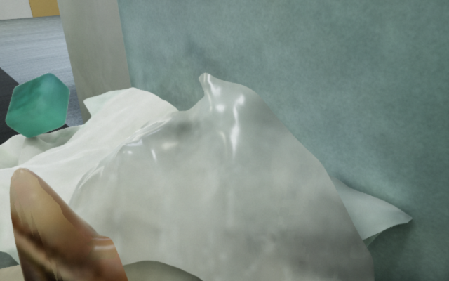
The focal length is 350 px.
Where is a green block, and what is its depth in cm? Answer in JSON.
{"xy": [41, 93], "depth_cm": 35.9}
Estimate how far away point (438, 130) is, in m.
0.200
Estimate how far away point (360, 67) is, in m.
0.221
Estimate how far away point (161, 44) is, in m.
0.393
